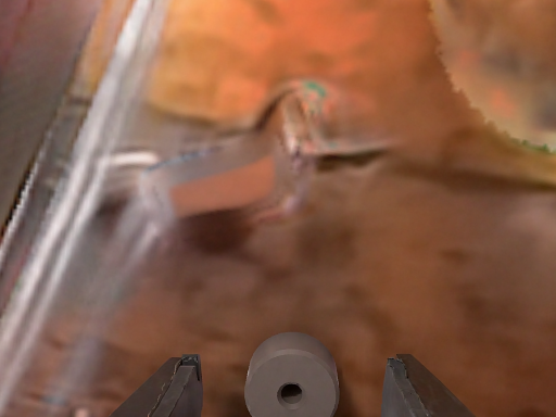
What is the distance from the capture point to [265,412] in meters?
0.103

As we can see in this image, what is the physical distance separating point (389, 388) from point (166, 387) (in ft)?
0.113

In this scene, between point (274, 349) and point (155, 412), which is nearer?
point (155, 412)

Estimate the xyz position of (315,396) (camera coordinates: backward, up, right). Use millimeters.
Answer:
(-102, -34, 7)

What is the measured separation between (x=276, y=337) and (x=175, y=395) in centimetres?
3.2

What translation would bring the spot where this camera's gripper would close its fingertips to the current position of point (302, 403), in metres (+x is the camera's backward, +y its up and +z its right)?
(-0.006, -0.005, 0.002)

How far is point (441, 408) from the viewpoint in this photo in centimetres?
7.3

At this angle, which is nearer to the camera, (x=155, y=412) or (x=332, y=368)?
(x=155, y=412)

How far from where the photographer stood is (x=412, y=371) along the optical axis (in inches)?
3.37

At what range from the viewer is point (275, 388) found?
10.2 cm

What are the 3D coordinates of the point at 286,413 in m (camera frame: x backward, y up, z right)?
(-0.103, -0.038, 0.002)

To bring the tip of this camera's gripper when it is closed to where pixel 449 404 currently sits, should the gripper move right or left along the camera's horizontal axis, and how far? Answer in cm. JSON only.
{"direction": "right", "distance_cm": 2.0}

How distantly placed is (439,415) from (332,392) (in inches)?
1.31

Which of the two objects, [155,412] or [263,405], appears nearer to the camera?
[155,412]

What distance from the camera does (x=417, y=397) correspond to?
76 millimetres

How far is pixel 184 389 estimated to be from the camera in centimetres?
8.2

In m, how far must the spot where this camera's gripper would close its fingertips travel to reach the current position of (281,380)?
0.006

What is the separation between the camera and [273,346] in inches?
4.09

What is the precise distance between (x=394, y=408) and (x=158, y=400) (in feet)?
0.114

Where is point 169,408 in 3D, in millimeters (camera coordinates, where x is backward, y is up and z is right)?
(-75, -27, -15)

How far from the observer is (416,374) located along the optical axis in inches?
3.34

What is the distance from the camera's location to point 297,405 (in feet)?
0.337
